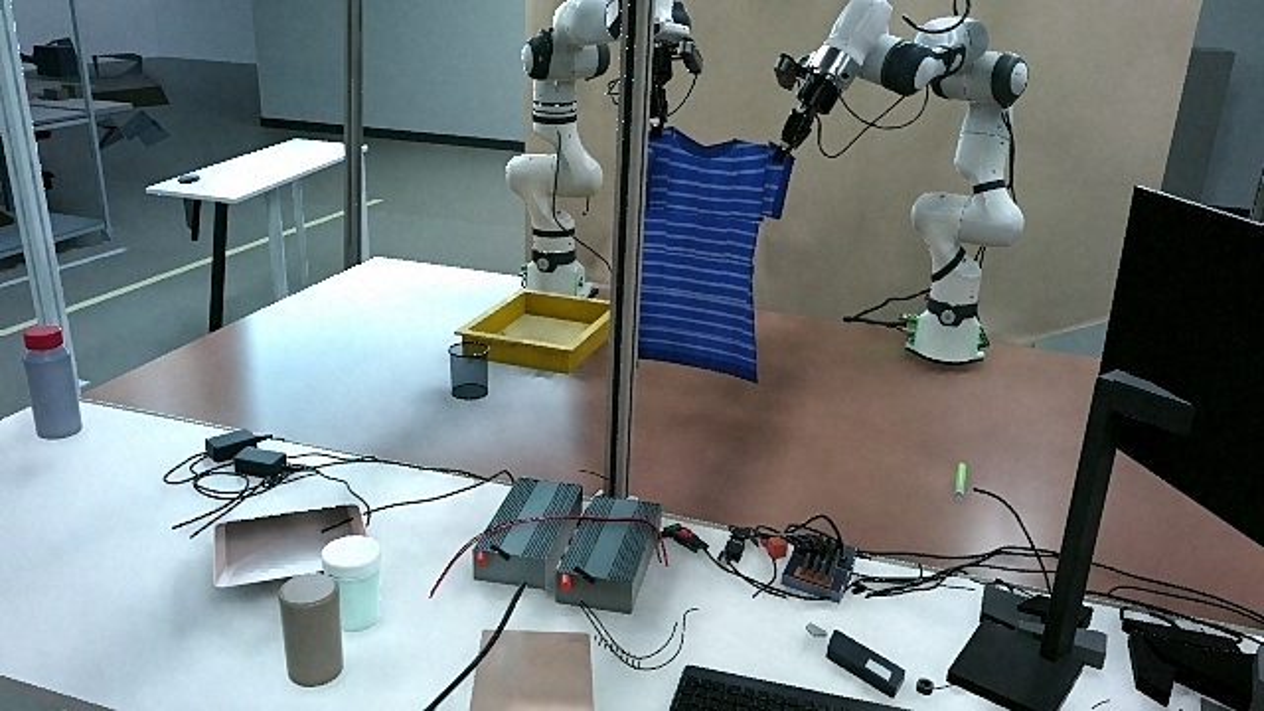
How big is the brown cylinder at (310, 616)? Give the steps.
Real size ~ 14.5 cm
Opposite edges: (307, 574), (316, 687)
Apparent size = sqrt((316 - 307)**2 + (687 - 574)**2) = 113 px
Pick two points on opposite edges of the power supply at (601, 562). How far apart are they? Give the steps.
Real size ~ 12.4 cm
Opposite edges: (566, 550), (643, 577)
Apparent size = sqrt((643 - 566)**2 + (577 - 550)**2) = 82 px
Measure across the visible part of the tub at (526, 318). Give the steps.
Real size ~ 33.0 cm
Opposite edges: (470, 320), (604, 340)
Apparent size = sqrt((604 - 470)**2 + (340 - 320)**2) = 135 px
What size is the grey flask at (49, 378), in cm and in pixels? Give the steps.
Real size ~ 21.8 cm
Opposite edges: (40, 326), (61, 438)
Apparent size = sqrt((61 - 40)**2 + (438 - 326)**2) = 114 px
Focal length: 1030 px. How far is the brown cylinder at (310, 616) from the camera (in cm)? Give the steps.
Distance from the camera = focal length * real size / apparent size = 1030 * 14.5 / 113 = 132.2 cm
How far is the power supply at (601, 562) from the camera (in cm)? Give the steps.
Distance from the camera = focal length * real size / apparent size = 1030 * 12.4 / 82 = 155.8 cm
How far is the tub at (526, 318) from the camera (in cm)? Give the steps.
Distance from the camera = focal length * real size / apparent size = 1030 * 33.0 / 135 = 251.8 cm
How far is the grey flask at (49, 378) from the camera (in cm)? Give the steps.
Distance from the camera = focal length * real size / apparent size = 1030 * 21.8 / 114 = 197.0 cm
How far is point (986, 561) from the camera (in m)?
1.69
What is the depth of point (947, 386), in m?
2.39
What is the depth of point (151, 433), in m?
2.01
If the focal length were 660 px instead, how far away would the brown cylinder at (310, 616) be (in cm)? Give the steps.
Distance from the camera = focal length * real size / apparent size = 660 * 14.5 / 113 = 84.7 cm
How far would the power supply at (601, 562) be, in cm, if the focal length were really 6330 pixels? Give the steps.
Distance from the camera = focal length * real size / apparent size = 6330 * 12.4 / 82 = 957.2 cm
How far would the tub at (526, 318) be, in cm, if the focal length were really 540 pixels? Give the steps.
Distance from the camera = focal length * real size / apparent size = 540 * 33.0 / 135 = 132.0 cm
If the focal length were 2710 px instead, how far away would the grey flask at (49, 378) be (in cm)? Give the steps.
Distance from the camera = focal length * real size / apparent size = 2710 * 21.8 / 114 = 518.2 cm
